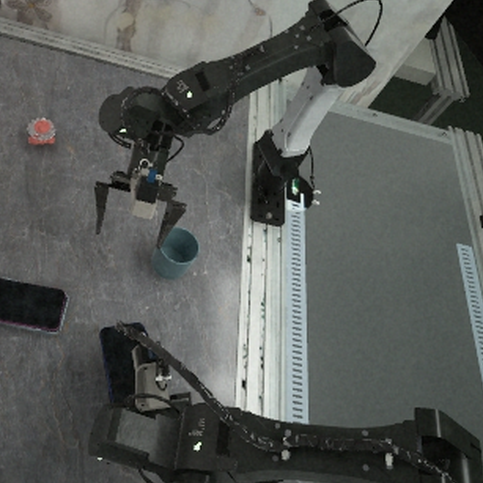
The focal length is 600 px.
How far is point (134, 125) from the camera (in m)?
0.865
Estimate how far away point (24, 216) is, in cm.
107.6
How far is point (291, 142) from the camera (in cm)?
107.1
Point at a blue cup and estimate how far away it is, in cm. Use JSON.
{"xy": [188, 247], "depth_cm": 108.3}
